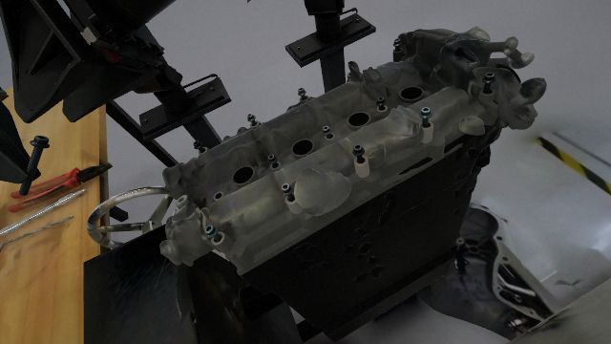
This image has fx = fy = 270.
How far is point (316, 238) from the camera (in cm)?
30.9
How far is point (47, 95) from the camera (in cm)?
19.3
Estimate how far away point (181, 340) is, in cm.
33.4
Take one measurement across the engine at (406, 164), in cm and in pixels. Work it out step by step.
Physical span ≈ 35.9 cm
Edges: (231, 266), (546, 83)
Apparent span = √((546 − 231)² + (266 − 83)²) = 364 px
